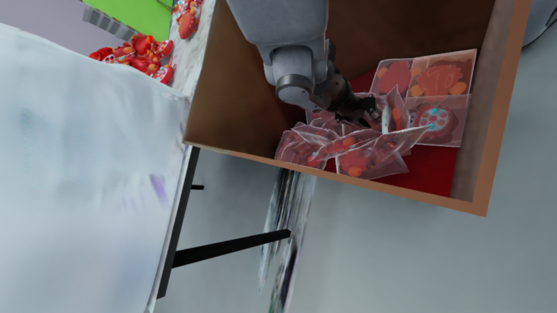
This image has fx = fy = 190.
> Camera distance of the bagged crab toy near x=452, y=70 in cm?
approx. 48.3 centimetres
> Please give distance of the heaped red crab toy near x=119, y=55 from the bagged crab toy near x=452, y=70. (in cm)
approx. 110.5 centimetres
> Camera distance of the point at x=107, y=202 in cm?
approx. 42.5 centimetres
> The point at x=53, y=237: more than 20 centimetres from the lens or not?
yes
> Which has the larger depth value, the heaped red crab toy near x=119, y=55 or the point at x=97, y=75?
the heaped red crab toy near x=119, y=55
